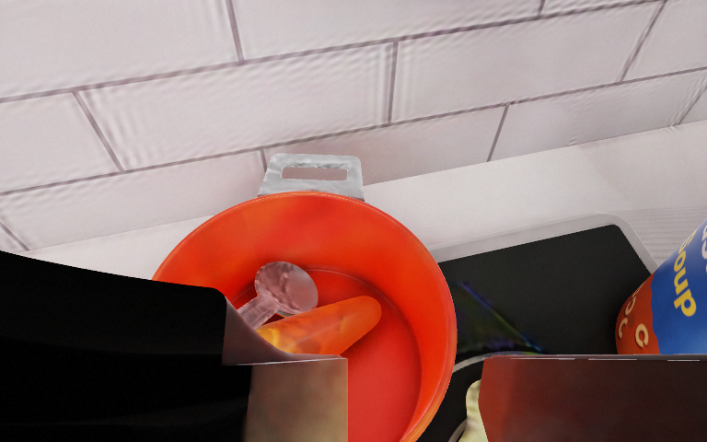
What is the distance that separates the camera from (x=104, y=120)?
15.6cm

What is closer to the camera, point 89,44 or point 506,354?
point 89,44

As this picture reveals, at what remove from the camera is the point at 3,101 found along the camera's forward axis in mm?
142

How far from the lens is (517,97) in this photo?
195 millimetres

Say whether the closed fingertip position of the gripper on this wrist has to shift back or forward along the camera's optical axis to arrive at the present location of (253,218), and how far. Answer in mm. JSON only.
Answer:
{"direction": "forward", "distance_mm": 64}

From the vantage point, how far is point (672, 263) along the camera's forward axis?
142 mm

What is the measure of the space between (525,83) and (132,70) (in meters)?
0.139

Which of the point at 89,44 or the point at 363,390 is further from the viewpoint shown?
the point at 363,390

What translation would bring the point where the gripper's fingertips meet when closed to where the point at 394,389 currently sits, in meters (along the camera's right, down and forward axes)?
(0.002, 0.024, 0.066)

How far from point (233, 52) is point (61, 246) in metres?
0.114

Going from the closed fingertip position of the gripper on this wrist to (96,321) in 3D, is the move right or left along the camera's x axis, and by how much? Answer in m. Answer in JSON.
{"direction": "left", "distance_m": 0.022}

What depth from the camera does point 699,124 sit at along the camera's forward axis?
9.43 inches

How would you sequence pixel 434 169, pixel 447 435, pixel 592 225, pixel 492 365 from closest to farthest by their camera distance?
pixel 492 365 < pixel 447 435 < pixel 592 225 < pixel 434 169

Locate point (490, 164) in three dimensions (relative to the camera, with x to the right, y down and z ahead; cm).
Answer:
(6.2, -2.6, 22.4)

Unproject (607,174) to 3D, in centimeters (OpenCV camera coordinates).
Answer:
(11.4, -2.1, 22.1)

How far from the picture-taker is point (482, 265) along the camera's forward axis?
18.6cm

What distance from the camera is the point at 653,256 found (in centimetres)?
19.7

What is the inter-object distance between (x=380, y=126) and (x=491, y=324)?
8.4 cm

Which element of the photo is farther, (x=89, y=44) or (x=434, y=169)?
(x=434, y=169)

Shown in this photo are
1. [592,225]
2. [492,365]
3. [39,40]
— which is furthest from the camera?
[592,225]

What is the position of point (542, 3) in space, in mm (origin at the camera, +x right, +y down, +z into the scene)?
(62, -71, 161)

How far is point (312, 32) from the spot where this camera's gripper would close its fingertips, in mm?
106

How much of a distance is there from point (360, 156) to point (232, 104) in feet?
0.190

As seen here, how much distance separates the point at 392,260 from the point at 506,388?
3.34 inches

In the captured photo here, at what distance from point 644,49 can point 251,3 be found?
5.95 inches

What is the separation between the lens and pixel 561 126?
0.217 m

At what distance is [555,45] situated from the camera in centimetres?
17.7
